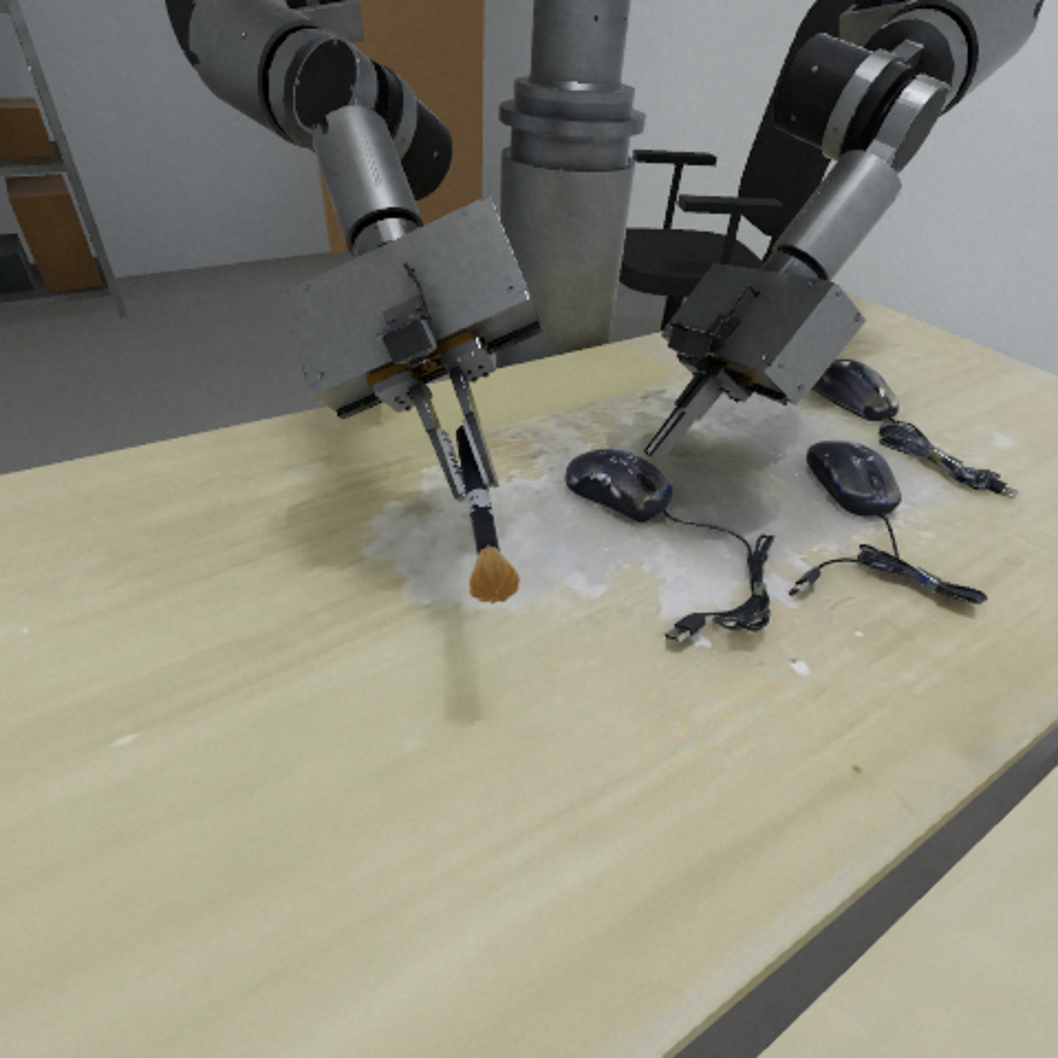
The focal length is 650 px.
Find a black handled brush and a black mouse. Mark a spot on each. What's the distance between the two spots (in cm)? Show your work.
Black handled brush: at (483, 583), depth ≈ 33.1 cm
Black mouse: at (642, 501), depth ≈ 54.4 cm
Gap across the image ≈ 12.8 cm
Depth gap = 54.4 - 33.1 = 21.3 cm
Distance = sqrt(gap across the image^2 + depth gap^2) = sqrt(12.8^2 + 21.3^2) = 24.9 cm
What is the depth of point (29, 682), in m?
0.40
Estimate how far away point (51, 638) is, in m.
0.43
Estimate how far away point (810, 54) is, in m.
0.48
